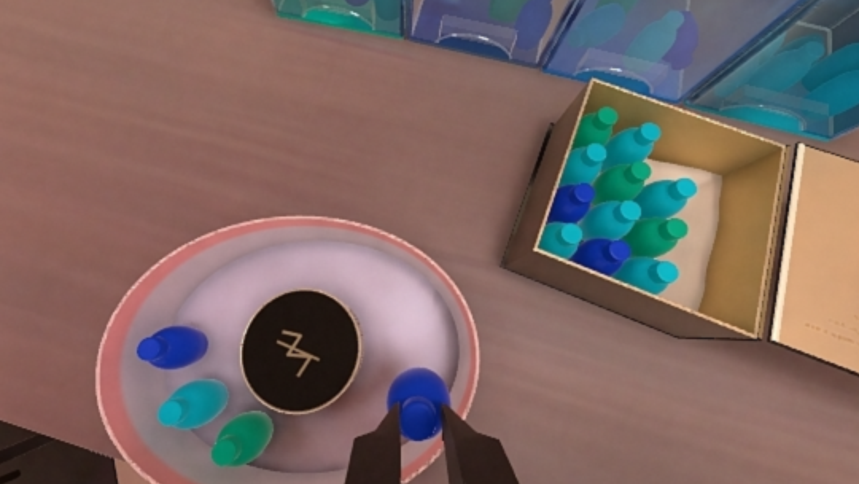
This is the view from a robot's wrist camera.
### For the next grasp on the round container located at (283, 336), shift left or shift right?
left

### Along the approach direction, how far is the round container located at (283, 336) past the fingertips?
7.7 cm

